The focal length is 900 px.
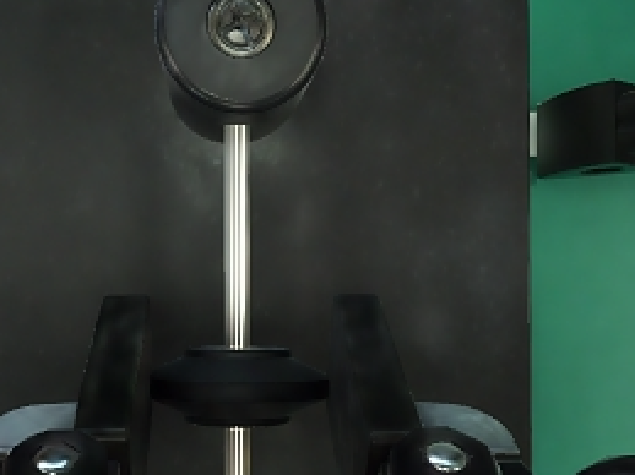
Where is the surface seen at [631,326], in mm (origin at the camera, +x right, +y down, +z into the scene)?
(98, 29, 296)

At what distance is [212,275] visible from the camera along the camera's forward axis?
0.549ft

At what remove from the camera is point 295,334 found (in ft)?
0.552

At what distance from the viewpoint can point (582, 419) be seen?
0.292m

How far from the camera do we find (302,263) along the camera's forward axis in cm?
17.0

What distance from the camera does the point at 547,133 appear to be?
0.274 metres

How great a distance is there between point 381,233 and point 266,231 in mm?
22

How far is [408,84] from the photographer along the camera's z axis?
175 mm

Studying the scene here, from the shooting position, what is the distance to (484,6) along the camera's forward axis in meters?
0.178

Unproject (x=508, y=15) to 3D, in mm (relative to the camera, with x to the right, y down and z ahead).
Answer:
(35, -42, 178)

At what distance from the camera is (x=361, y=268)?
0.561 ft

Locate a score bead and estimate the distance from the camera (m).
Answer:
(258, 400), 0.132 m
